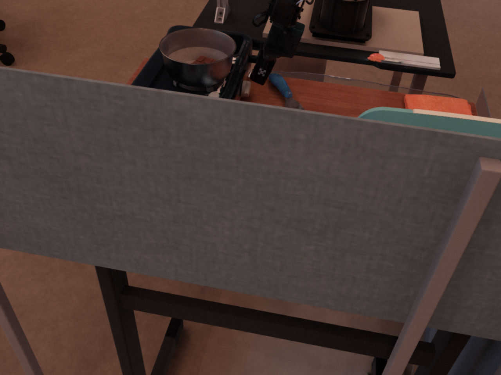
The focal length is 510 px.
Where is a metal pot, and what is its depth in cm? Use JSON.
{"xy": [180, 48], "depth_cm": 82.9}
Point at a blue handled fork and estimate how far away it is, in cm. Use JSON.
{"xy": [285, 90], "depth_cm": 85.2}
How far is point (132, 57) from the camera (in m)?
2.387
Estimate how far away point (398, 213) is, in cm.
53.8
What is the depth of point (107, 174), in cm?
58.2
